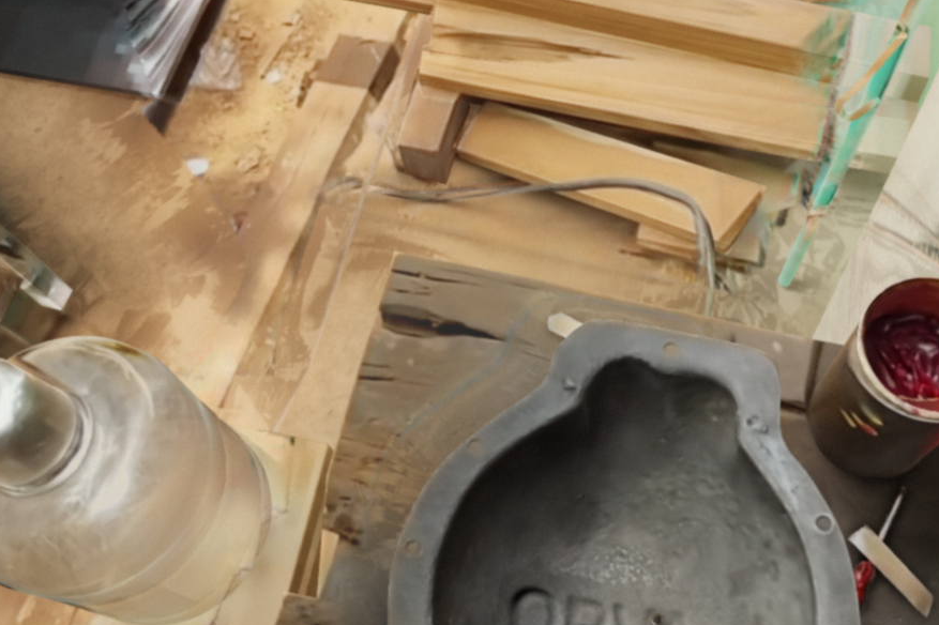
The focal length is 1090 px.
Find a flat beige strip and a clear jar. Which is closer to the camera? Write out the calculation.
Flat beige strip: pixel (881, 564), depth: about 90.5 cm
Clear jar: pixel (168, 546), depth: about 111.7 cm
Depths: 90.5 < 111.7
Closer to the camera: flat beige strip
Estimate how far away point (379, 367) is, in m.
1.015
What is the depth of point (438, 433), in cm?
98.5
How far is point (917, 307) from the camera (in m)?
0.861
